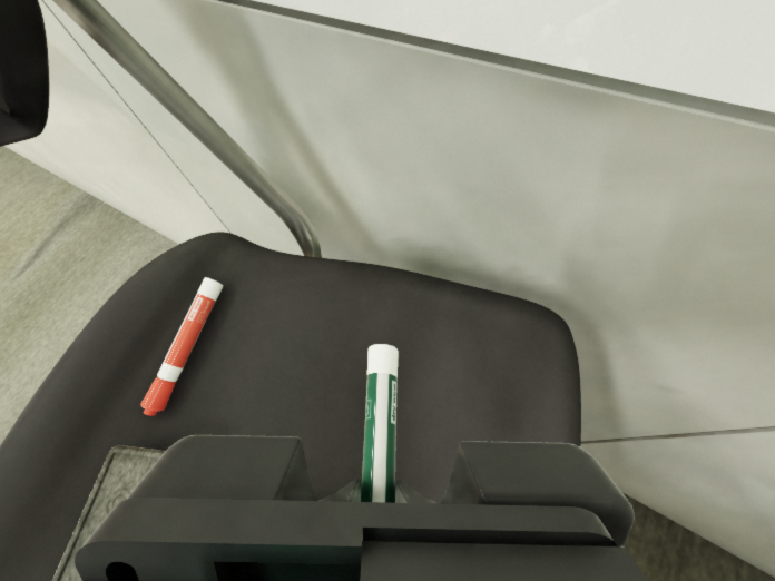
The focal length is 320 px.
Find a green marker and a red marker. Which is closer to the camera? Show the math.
Green marker: at (374, 488), depth ≈ 13.8 cm
Red marker: at (189, 334), depth ≈ 27.2 cm
Depths: 13.8 < 27.2
Closer to the camera: green marker
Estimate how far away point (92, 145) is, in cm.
78.0
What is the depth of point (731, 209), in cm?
18.4
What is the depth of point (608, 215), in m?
0.226
